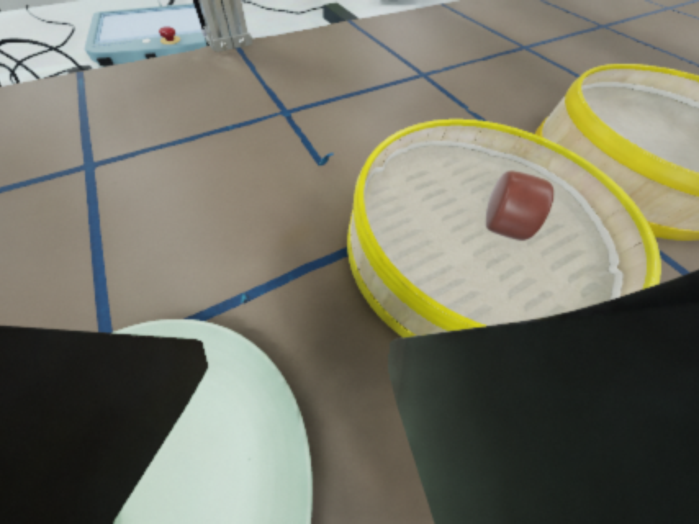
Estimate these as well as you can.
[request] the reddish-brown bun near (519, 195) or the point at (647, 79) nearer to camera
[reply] the reddish-brown bun near (519, 195)
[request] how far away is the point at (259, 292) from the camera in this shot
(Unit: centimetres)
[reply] 22.4 centimetres
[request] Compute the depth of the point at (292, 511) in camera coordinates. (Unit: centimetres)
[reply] 14.2 centimetres
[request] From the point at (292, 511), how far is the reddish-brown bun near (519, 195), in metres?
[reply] 0.263 metres
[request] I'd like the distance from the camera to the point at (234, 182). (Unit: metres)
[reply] 0.286 metres
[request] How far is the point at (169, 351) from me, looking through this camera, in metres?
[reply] 0.063 metres
